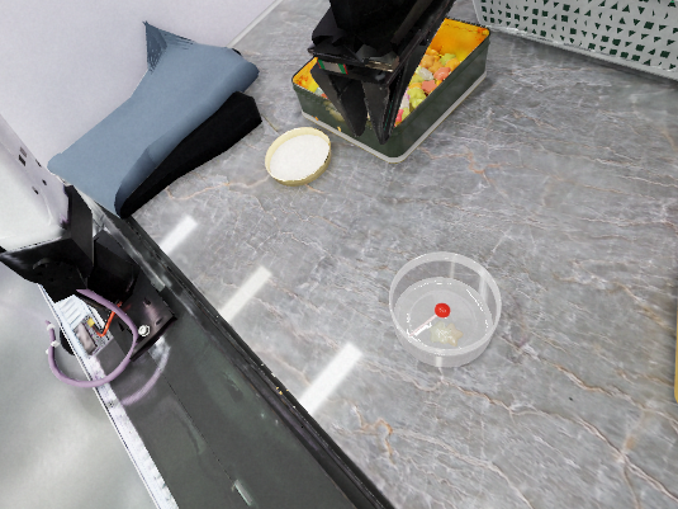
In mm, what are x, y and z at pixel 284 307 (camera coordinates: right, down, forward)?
(-59, 56, 389)

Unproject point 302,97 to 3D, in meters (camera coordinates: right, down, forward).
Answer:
(-0.049, -0.199, 0.471)

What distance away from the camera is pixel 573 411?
0.306 m

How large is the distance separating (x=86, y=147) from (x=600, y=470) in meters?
0.700

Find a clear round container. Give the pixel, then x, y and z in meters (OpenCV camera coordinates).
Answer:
(406, 304), at (0.061, 0.046, 0.365)

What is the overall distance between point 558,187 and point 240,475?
39.9 centimetres

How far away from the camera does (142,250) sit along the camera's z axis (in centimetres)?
47.6

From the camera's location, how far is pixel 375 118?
1.046ft

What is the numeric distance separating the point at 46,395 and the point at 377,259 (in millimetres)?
404

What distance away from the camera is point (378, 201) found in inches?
16.73

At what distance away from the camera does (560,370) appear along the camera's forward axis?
320mm

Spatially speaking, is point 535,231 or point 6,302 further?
point 6,302

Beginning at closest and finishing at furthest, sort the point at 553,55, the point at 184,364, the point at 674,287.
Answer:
the point at 674,287, the point at 184,364, the point at 553,55

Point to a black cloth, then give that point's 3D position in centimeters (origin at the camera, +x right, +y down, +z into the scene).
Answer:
[226, 126], at (-16.2, -18.1, 51.3)

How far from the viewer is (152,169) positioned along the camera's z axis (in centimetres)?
51.5

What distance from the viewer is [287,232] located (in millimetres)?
431

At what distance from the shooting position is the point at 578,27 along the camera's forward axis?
42.0cm

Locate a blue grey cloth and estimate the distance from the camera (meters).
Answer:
(189,86), 0.544 meters

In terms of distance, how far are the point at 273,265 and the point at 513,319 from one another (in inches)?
9.34

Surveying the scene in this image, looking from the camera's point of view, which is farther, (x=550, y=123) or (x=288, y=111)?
(x=288, y=111)
